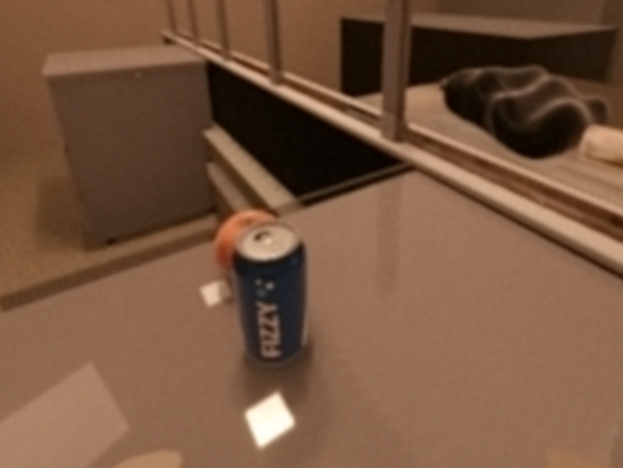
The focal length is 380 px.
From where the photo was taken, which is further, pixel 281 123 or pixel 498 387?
pixel 281 123

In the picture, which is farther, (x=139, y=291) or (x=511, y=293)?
(x=139, y=291)

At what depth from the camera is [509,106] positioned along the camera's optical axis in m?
0.682

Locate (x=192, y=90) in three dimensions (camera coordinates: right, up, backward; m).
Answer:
(-0.558, 0.736, -1.770)

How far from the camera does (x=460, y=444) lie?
1.078 ft

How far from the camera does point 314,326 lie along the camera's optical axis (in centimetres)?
42.6

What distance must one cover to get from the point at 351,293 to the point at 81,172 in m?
1.717

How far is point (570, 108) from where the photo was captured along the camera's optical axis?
629mm

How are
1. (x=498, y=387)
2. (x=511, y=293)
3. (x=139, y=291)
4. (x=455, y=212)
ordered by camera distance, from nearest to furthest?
(x=498, y=387) < (x=511, y=293) < (x=139, y=291) < (x=455, y=212)

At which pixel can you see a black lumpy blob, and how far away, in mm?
[503, 103], 690 mm

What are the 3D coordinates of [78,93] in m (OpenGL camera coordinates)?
(-0.950, 0.627, -1.581)

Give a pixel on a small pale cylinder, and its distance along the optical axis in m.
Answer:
(622, 156), 0.579 m

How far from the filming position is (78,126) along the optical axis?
165.5 centimetres

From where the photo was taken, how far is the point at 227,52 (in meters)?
1.497

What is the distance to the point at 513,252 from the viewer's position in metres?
0.492

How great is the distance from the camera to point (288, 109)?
1155 mm

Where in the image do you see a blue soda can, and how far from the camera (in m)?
(276, 324), 0.356 m

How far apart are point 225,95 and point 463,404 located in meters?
1.657

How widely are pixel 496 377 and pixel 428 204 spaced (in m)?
0.291

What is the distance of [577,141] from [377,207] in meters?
0.423
